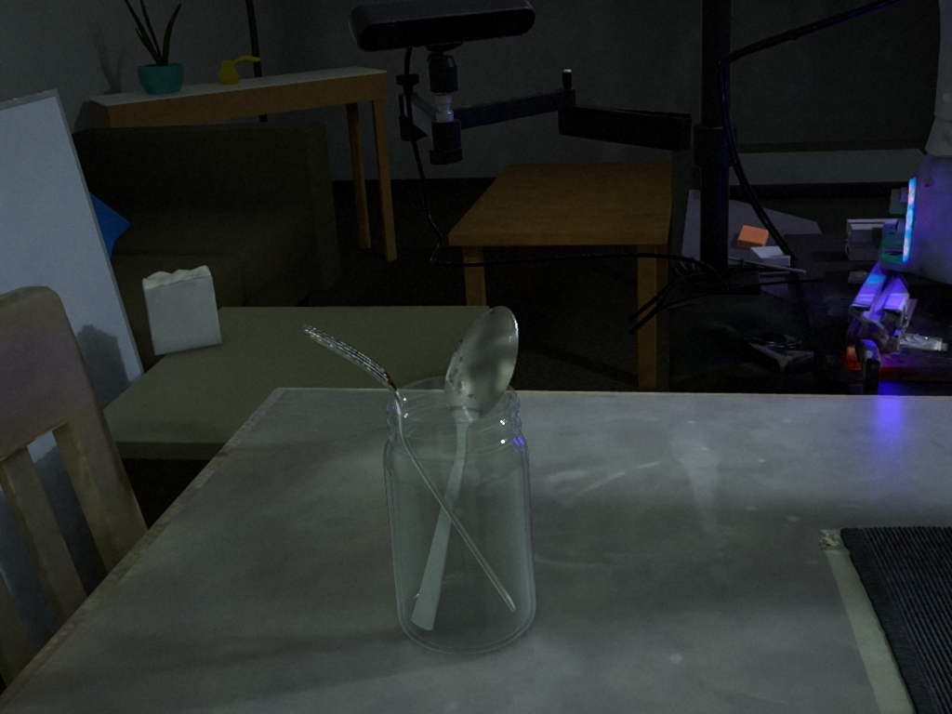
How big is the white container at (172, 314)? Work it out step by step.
Physical size ~ 14.2 cm
Edge pixels: (175, 271), (188, 349)
Apparent size = sqrt((188 - 175)**2 + (349 - 271)**2) = 79 px
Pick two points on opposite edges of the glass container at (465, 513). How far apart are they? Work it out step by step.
Physical size ~ 7.5 cm
Edge pixels: (388, 517), (531, 511)
Apparent size = sqrt((531 - 388)**2 + (517 - 511)**2) = 143 px
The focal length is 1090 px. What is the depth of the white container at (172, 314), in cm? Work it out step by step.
Depth = focal length * physical size / apparent size = 1090 * 14.2 / 79 = 195.9 cm
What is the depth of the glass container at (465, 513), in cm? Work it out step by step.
Depth = focal length * physical size / apparent size = 1090 * 7.5 / 143 = 57.2 cm
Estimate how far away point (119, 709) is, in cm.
55.1
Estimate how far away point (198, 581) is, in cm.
66.1
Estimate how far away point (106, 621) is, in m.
0.63
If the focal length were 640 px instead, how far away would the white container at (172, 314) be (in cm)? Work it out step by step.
Depth = focal length * physical size / apparent size = 640 * 14.2 / 79 = 115.0 cm
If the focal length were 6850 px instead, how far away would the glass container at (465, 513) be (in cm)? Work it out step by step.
Depth = focal length * physical size / apparent size = 6850 * 7.5 / 143 = 359.3 cm
